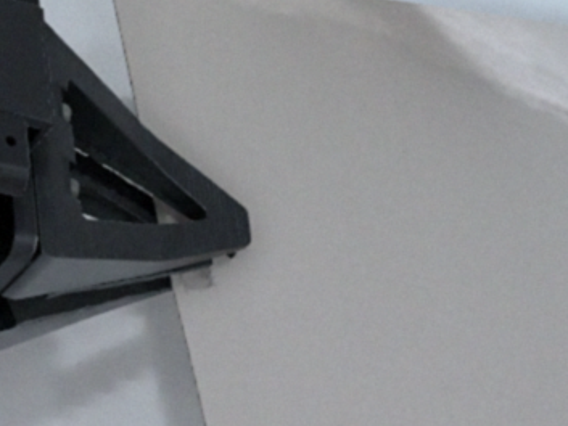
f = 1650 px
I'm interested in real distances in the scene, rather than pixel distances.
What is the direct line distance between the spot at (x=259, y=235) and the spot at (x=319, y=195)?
22 millimeters

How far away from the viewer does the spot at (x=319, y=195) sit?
440 millimeters

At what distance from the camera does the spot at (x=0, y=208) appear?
358 millimeters

